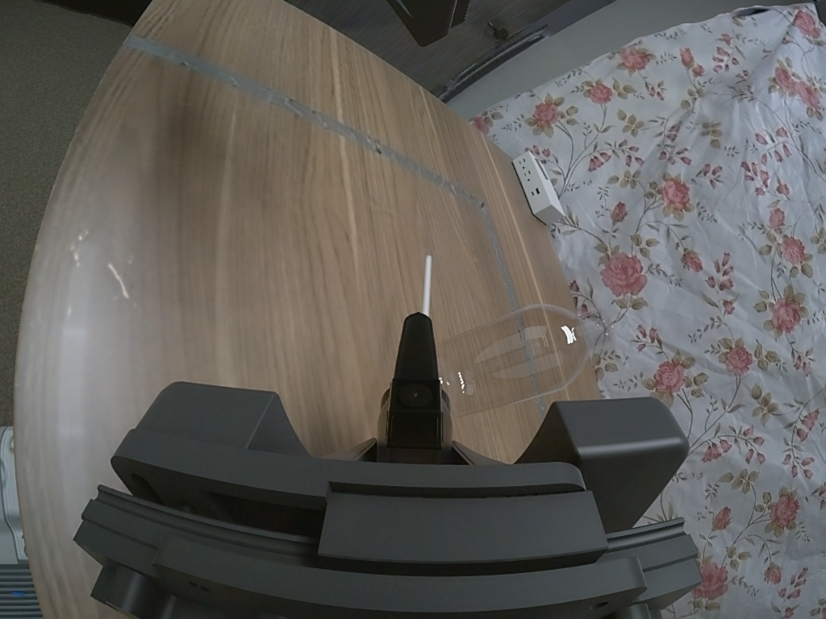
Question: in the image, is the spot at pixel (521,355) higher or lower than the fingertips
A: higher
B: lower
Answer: A

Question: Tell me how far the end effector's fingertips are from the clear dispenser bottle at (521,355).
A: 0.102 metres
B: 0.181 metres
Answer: A

